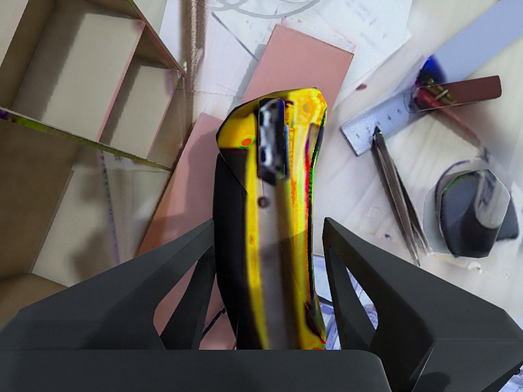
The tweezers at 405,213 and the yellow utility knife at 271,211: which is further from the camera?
the tweezers
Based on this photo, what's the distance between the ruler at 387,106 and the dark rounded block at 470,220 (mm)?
110mm
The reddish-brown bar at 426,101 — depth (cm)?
18.3cm
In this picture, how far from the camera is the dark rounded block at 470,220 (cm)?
17.3cm
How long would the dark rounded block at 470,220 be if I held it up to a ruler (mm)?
69mm
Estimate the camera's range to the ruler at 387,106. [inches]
7.7in
